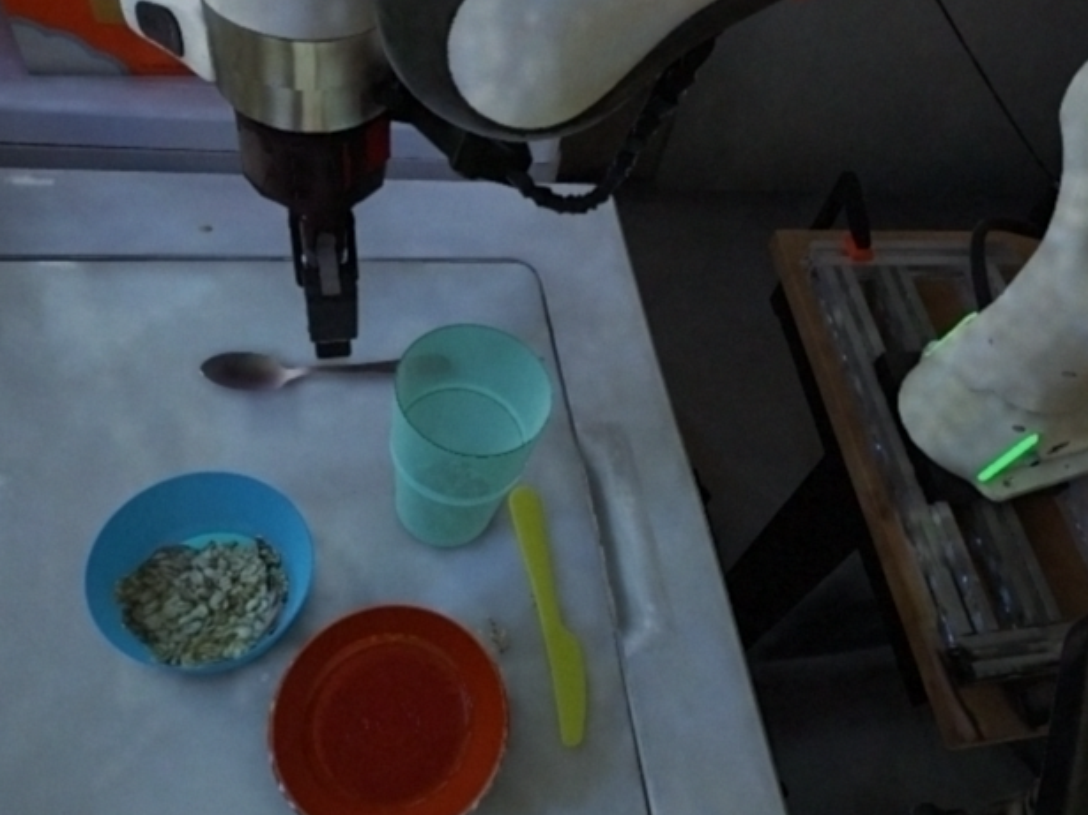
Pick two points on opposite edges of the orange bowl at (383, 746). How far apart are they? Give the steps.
Real size ≈ 12.0 cm
Opposite edges: (271, 724), (505, 724)
Size in pixels = 505 − 271 = 234 px
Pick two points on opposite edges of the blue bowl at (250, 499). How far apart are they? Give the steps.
Real size ≈ 11.7 cm
Opposite edges: (104, 523), (293, 618)
Size in pixels = √((293 − 104)² + (618 − 523)²) = 212 px
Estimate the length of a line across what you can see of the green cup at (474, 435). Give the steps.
Real size ≈ 8.3 cm
Opposite edges: (391, 429), (537, 441)
Size in pixels = √((537 − 391)² + (441 − 429)²) = 146 px
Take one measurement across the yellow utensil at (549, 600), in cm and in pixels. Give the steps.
Real size ≈ 17.0 cm
Opposite edges: (524, 486), (581, 739)
Size in pixels = √((581 − 524)² + (739 − 486)²) = 259 px
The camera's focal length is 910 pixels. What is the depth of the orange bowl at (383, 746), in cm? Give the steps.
Distance = focal length × real size ÷ size in pixels = 910 × 12.0 ÷ 234 = 46.7 cm
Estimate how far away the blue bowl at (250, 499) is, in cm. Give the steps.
Distance = focal length × real size ÷ size in pixels = 910 × 11.7 ÷ 212 = 50.2 cm
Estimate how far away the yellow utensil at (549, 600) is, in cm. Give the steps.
Distance = focal length × real size ÷ size in pixels = 910 × 17.0 ÷ 259 = 59.7 cm
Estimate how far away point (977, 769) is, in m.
1.579
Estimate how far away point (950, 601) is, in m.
0.837
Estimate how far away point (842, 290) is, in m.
1.034
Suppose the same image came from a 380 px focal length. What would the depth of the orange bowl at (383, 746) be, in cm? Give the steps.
Distance = focal length × real size ÷ size in pixels = 380 × 12.0 ÷ 234 = 19.5 cm
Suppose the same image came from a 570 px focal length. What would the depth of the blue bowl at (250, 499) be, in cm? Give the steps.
Distance = focal length × real size ÷ size in pixels = 570 × 11.7 ÷ 212 = 31.5 cm
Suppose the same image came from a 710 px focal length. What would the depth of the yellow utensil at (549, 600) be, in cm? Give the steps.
Distance = focal length × real size ÷ size in pixels = 710 × 17.0 ÷ 259 = 46.6 cm
